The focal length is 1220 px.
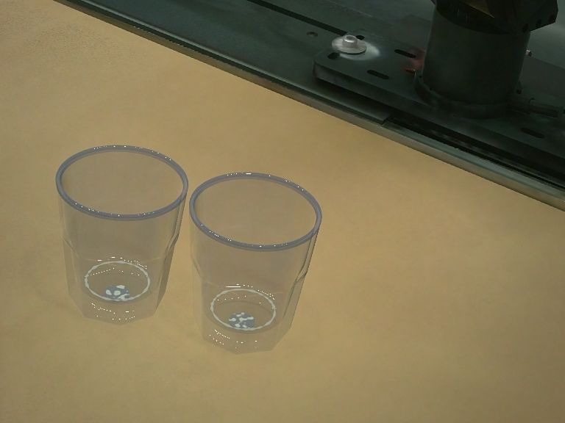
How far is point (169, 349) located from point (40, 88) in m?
0.269

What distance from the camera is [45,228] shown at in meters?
0.667

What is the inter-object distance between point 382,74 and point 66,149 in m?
0.218

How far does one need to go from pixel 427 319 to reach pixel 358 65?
237 millimetres

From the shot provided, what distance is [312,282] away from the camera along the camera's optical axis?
654 millimetres

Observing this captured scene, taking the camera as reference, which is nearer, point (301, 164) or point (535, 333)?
point (535, 333)

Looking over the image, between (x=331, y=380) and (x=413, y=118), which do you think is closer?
(x=331, y=380)

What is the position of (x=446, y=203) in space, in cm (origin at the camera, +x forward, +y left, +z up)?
(73.5, -9.9, 0.5)

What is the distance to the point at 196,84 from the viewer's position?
82.4cm

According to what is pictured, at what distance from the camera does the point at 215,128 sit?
2.550ft

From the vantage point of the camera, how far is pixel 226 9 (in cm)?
90.5

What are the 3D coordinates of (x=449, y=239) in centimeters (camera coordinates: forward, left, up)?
(70.4, -9.6, -1.6)

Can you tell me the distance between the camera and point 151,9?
0.890 metres

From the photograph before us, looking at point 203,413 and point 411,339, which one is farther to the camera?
point 411,339

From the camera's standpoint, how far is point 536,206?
0.744 meters

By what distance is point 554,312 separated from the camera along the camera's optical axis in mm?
657

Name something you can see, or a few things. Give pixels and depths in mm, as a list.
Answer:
- small clear glass [146, 197]: 621 mm

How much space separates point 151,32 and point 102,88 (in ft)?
0.270
